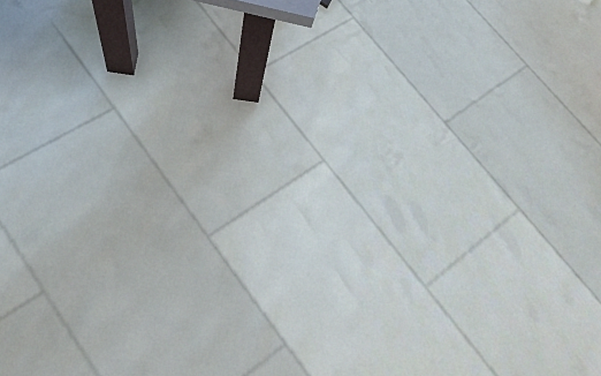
What's farther from the viewpoint: the spot at 226,4 or the spot at 120,62?
spot at 120,62
the spot at 129,61 vs the spot at 271,30, which is further away
spot at 129,61
If I'm looking through this camera, how far away is the spot at 257,25? Give it in cm. Digits only.
59.5
